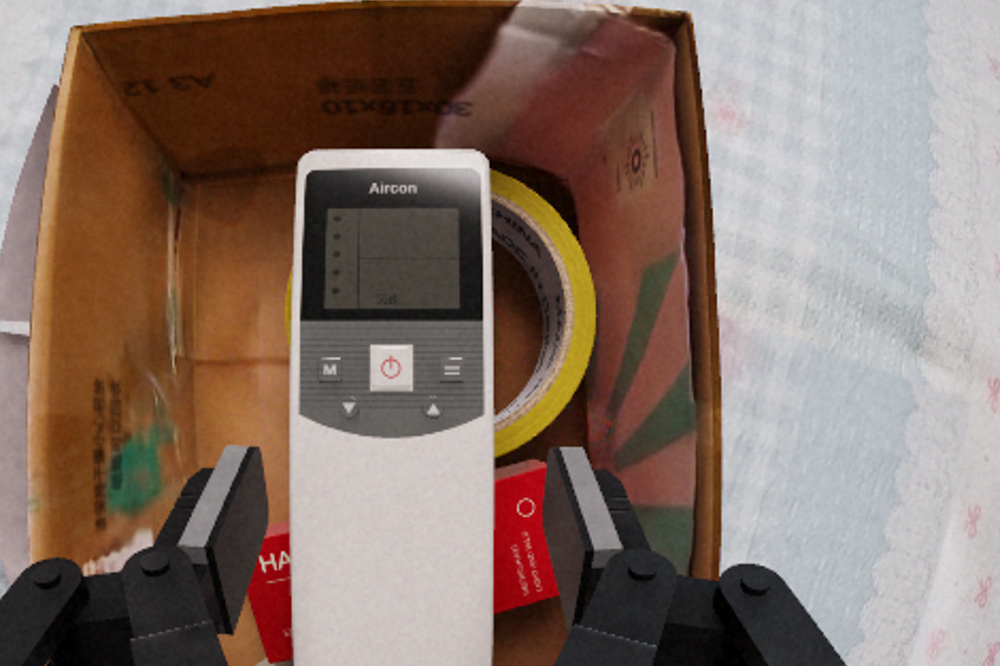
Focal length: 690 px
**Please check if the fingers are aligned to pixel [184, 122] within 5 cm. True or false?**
false

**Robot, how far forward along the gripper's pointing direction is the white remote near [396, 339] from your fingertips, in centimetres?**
4.3

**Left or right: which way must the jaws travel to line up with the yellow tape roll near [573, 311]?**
right

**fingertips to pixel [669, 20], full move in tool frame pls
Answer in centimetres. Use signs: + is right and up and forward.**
6.7, 10.2, 5.1

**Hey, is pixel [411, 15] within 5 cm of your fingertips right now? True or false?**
false

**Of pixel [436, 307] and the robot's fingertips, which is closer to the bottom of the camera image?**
the robot's fingertips

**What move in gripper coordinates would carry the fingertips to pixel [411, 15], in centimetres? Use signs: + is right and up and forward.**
0.1, 10.0, 5.5

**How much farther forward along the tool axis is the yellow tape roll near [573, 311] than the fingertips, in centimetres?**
6.5

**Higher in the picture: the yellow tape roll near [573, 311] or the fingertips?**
the yellow tape roll near [573, 311]

